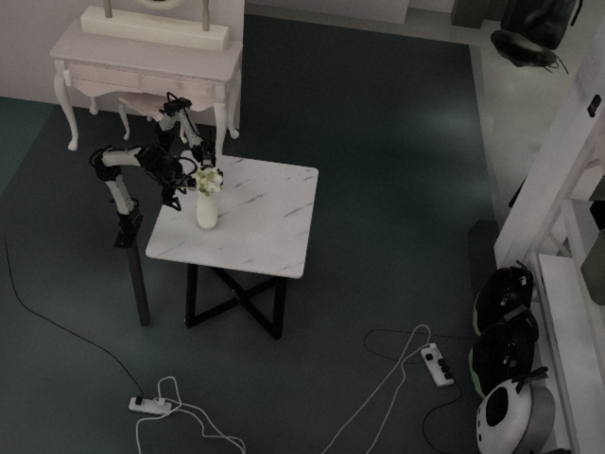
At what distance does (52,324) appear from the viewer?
343.6 cm

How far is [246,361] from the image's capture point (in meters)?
3.398

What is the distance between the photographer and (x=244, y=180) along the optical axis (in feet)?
10.616

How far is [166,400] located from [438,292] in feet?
5.502

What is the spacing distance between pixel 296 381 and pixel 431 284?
1.069 metres

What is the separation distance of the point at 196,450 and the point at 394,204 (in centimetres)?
207.2

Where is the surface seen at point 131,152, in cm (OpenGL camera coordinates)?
(-67.0, 29.1, -253.3)

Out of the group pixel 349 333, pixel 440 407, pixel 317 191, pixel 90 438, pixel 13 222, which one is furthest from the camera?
pixel 317 191

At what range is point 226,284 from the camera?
3730 millimetres

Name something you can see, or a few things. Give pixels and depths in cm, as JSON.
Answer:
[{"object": "white power strip", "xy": [429, 353], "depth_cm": 351.1}, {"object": "white vase", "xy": [205, 220], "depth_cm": 294.7}, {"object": "white hard shell backpack", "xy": [509, 413], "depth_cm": 296.4}, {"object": "black backpack", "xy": [508, 346], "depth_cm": 313.8}]

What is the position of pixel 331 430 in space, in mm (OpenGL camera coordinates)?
(142, -1004, -3182)

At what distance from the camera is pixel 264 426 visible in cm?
316.5

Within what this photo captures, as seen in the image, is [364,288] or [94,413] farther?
[364,288]

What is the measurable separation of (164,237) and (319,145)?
197.4 cm

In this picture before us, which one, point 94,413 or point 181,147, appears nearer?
point 94,413

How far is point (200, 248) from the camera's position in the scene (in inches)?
115.05

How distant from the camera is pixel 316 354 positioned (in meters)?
3.470

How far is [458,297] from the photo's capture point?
12.562 feet
